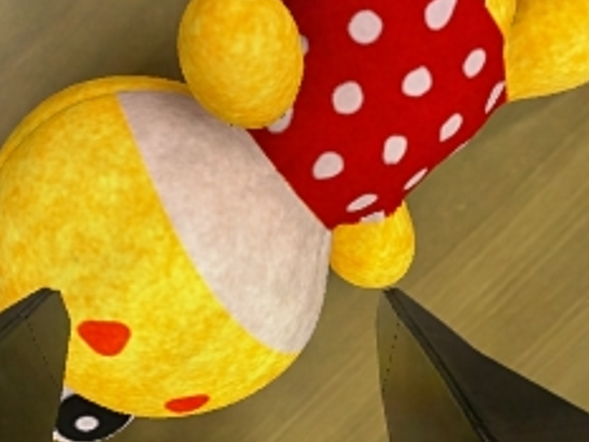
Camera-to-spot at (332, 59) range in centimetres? 21.9
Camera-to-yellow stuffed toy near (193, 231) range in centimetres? 20.9
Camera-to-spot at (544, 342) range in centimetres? 34.4
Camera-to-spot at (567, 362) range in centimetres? 35.0
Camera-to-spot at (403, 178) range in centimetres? 24.1
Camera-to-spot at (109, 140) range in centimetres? 20.9
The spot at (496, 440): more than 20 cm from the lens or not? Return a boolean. False
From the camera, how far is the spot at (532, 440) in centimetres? 8.3
